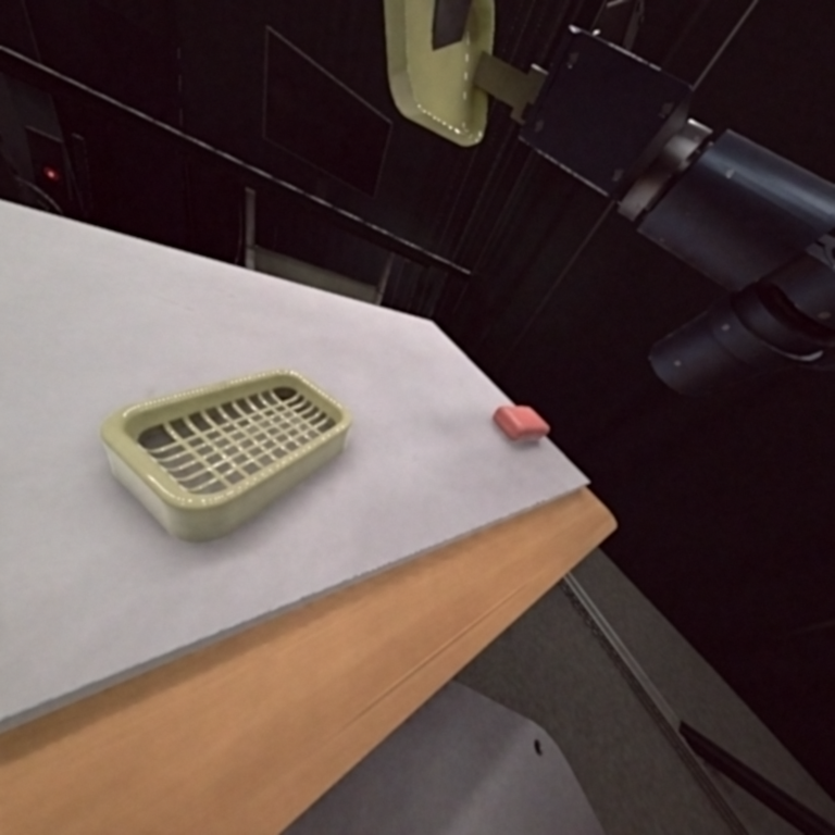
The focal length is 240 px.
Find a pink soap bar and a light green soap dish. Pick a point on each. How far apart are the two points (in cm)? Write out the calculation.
Pink soap bar: pixel (531, 428), depth: about 34.0 cm
Light green soap dish: pixel (187, 516), depth: about 11.7 cm
Difference across the image: about 27.0 cm
Depth difference = 34.0 - 11.7 = 22.3 cm
Straight-line distance = sqrt(difference across the image^2 + depth difference^2) = sqrt(27.0^2 + 22.3^2) = 35.0 cm
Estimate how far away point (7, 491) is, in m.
0.116
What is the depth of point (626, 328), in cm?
105.6
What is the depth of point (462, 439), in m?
0.303
